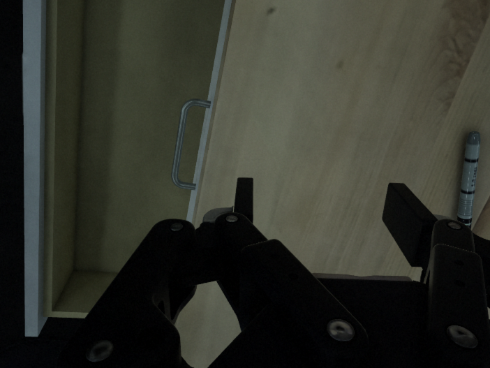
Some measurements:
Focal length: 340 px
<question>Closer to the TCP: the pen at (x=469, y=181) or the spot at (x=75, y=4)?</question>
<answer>The pen at (x=469, y=181)</answer>
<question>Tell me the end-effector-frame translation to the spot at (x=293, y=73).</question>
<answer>0.003 metres left, 0.046 metres up, 0.109 metres forward</answer>
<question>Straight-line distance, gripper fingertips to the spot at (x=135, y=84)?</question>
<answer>Roughly 0.441 metres</answer>
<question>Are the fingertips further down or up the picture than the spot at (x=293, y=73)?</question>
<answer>Down</answer>
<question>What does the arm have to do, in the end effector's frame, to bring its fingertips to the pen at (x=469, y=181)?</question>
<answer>0.163 metres right, 0.051 metres down, 0.128 metres forward</answer>
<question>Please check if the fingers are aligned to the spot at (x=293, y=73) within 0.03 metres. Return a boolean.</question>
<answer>False</answer>
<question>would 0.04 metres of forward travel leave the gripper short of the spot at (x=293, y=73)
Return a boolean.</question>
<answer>True</answer>
